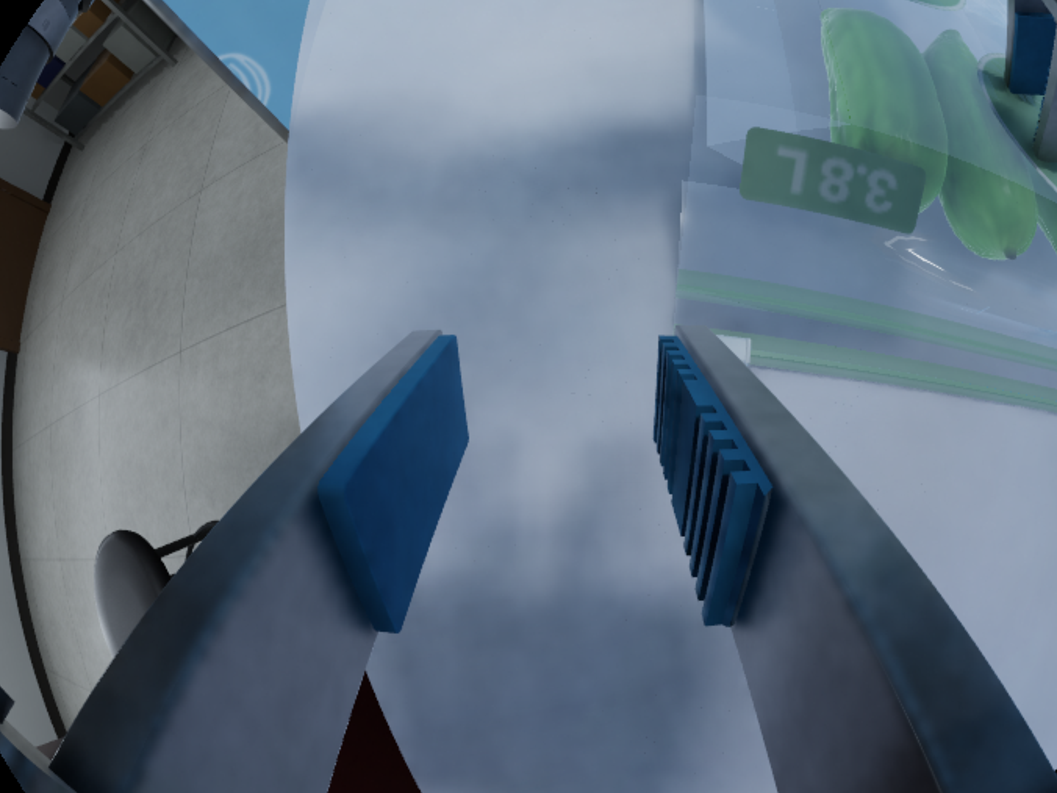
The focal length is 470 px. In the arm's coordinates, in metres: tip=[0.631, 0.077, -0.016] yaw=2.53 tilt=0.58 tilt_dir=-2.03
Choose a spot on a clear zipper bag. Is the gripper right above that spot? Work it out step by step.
Clear zipper bag: pixel (1043, 288)
Spot straight below the gripper: (592, 426)
Offset right in the image ≈ 0.188 m
Offset up in the image ≈ 0.046 m
Image right, in the arm's axes = (cos(yaw), sin(yaw)) = (cos(2.53), sin(2.53)) = (-0.819, 0.574)
Image up, in the arm's axes = (-sin(yaw), cos(yaw)) = (-0.574, -0.819)
Move = offset right * image right + offset up * image up = 0.188 * (-0.819, 0.574) + 0.046 * (-0.574, -0.819) = (-0.180, 0.070) m
New position = tip + move = (0.631, 0.077) + (-0.180, 0.070) = (0.451, 0.147) m
Distance to move = sqrt((-0.180)^2 + 0.070^2) = 0.193 m
Lined up (within 0.02 m)? 0.193 >= 0.02, so no
